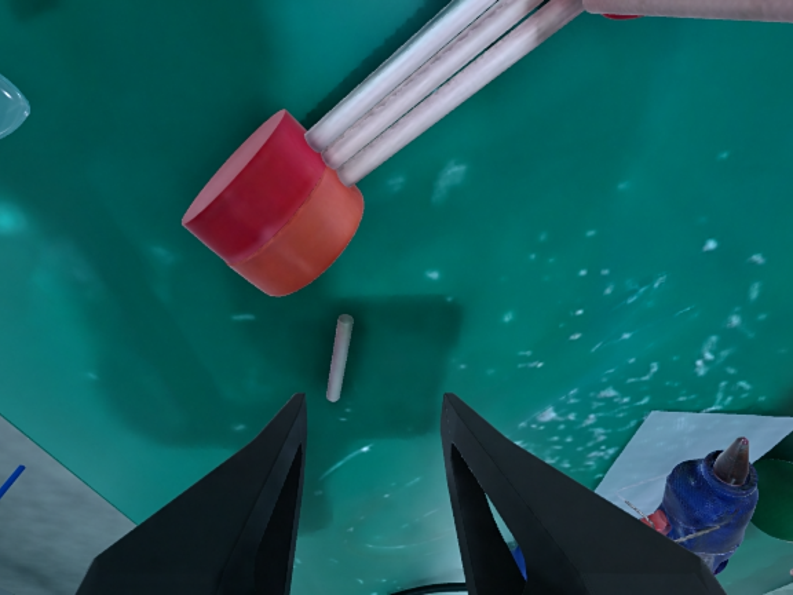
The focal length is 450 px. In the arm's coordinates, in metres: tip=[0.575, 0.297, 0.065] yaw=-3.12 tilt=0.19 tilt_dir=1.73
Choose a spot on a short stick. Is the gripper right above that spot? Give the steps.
Short stick: pixel (332, 391)
Spot straight below the gripper: (370, 357)
Gap right in the picture ≈ -0.013 m
Gap up in the picture ≈ -0.012 m
Picture right, in the arm's axes = (cos(yaw), sin(yaw)) = (cos(-3.12), sin(-3.12)) = (-1.000, -0.022)
Picture up, in the arm's axes = (-sin(yaw), cos(yaw)) = (0.022, -1.000)
Move = gap right × picture right + gap up × picture up = -0.013 × (-1.000, -0.022) + (-0.012) × (0.022, -1.000) = (0.013, 0.012) m
Goal = tip + move = (0.575, 0.297) + (0.013, 0.012) = (0.588, 0.309) m
Distance to move = √(0.013² + 0.012²) = 0.018 m
Lined up (within 0.02 m)? 0.018 < 0.02, so yes
